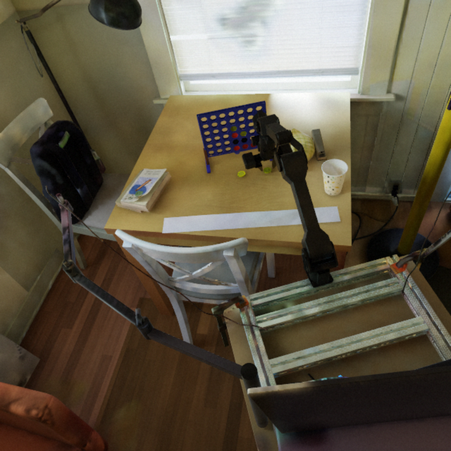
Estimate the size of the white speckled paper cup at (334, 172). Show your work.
True size ≈ 12.9 cm
Edges: (334, 159), (334, 195)
Apparent size = 195 - 159 = 36 px
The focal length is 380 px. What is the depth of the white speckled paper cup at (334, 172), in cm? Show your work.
Distance = focal length * true size / apparent size = 380 * 12.9 / 36 = 136.2 cm
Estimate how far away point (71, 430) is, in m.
1.18
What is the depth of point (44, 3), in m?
1.76
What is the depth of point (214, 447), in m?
1.58
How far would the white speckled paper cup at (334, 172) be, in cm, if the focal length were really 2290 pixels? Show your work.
Distance = focal length * true size / apparent size = 2290 * 12.9 / 36 = 820.6 cm
